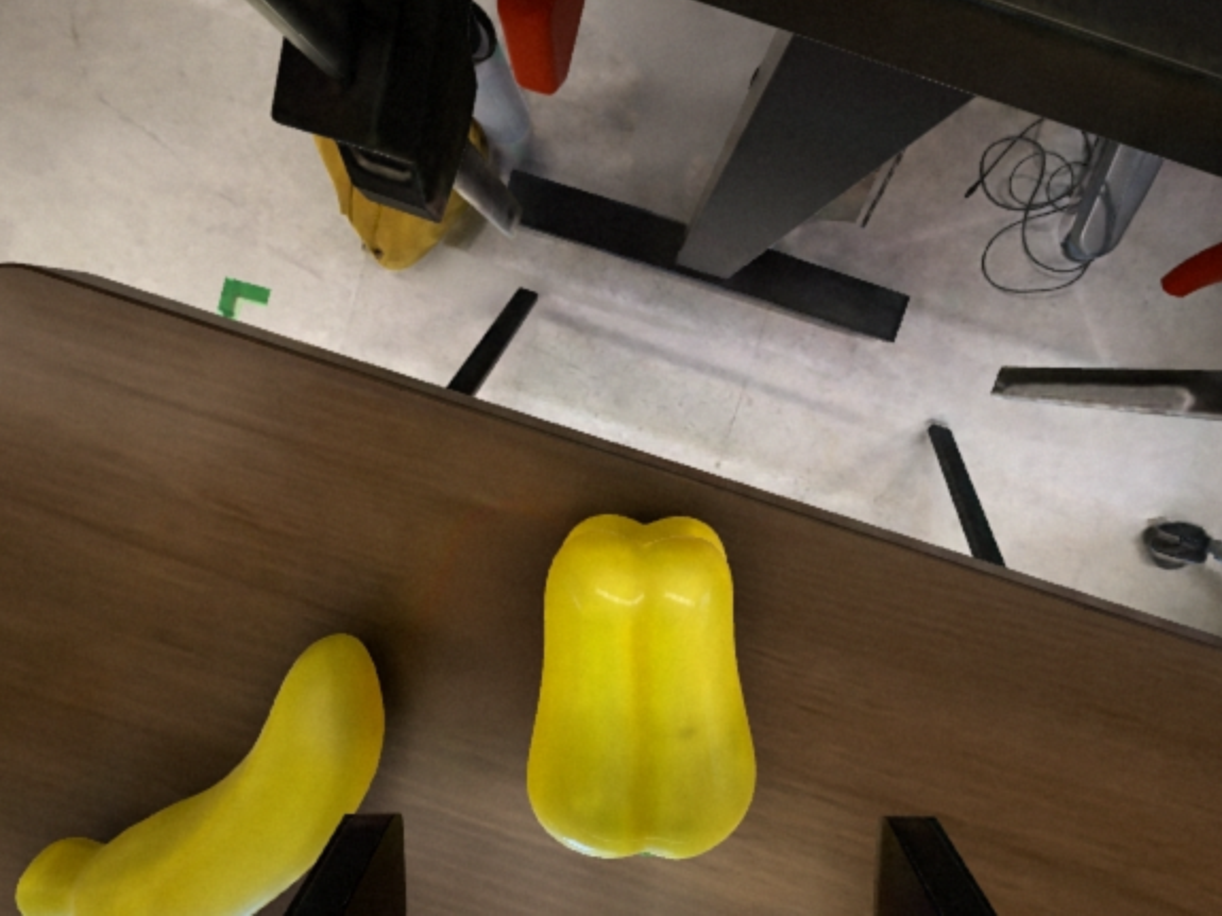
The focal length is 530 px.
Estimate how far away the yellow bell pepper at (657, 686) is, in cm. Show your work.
Physical span ≈ 3.8 cm
Edges: (539, 686), (741, 686)
Span in pixels = 741 - 539 = 202 px
Distance = focal length × physical span / span in pixels = 530 × 3.8 / 202 = 10.0 cm
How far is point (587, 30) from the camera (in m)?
0.77
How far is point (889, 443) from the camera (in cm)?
83.4
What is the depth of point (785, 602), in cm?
13.4
